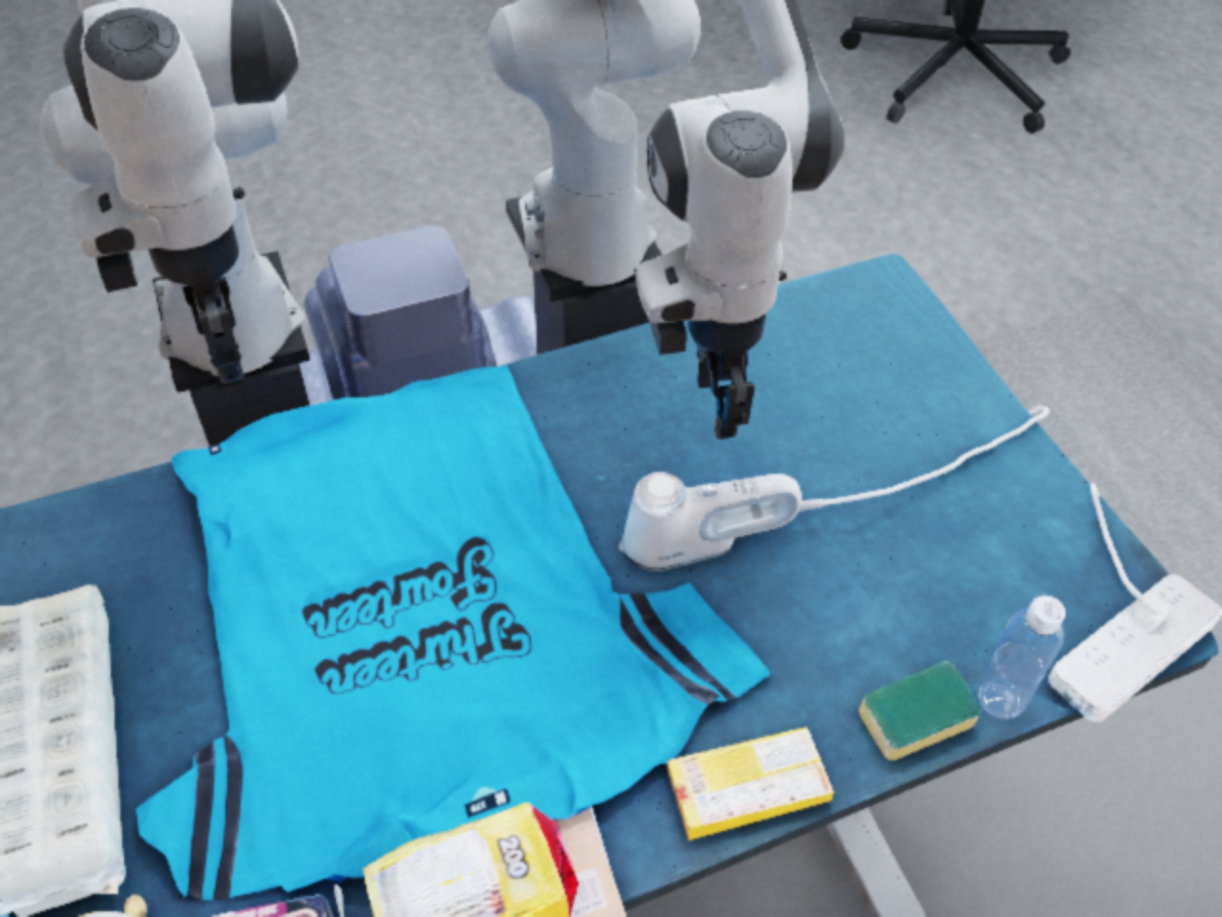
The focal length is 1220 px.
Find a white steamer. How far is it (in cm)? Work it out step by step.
Location: (652, 528)
Edge pixels: (626, 521), (784, 523)
Span in the image = sqrt((784 - 626)^2 + (523 - 521)^2) = 158 px
Actual span: about 18.2 cm
Distance = focal length * actual span / span in the image = 1220 * 18.2 / 158 = 140.5 cm
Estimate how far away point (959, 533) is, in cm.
142.6
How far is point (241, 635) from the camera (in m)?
1.308
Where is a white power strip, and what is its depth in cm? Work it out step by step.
Location: (1114, 667)
Edge pixels: (1112, 619), (1158, 674)
Span in the image = sqrt((1158 - 1112)^2 + (674 - 619)^2) = 72 px
Actual span: about 7.2 cm
Distance = focal length * actual span / span in the image = 1220 * 7.2 / 72 = 122.0 cm
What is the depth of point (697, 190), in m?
1.049
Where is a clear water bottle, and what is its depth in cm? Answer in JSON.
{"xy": [1009, 667], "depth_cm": 120.2}
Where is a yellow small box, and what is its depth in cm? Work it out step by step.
Location: (711, 782)
Edge pixels: (678, 800), (820, 760)
Span in the image = sqrt((820 - 678)^2 + (800 - 760)^2) = 148 px
Actual span: about 15.0 cm
Distance = focal length * actual span / span in the image = 1220 * 15.0 / 148 = 123.6 cm
